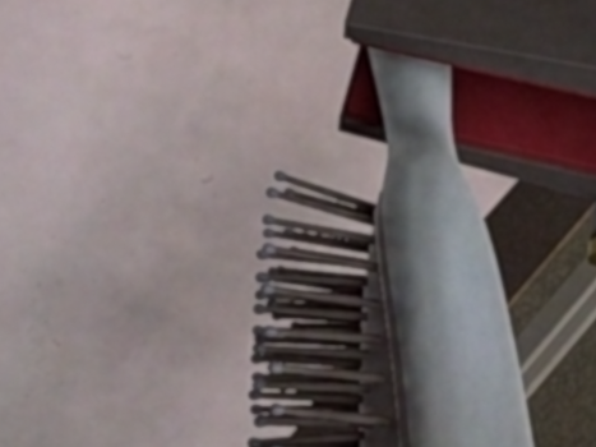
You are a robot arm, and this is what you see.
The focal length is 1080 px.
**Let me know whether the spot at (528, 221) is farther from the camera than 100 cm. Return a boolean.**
False

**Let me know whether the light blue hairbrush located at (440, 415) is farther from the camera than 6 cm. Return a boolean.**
True

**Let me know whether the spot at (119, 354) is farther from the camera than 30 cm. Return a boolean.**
True

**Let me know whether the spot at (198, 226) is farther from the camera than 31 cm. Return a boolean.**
True

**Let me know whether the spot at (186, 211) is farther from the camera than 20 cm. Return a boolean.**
True

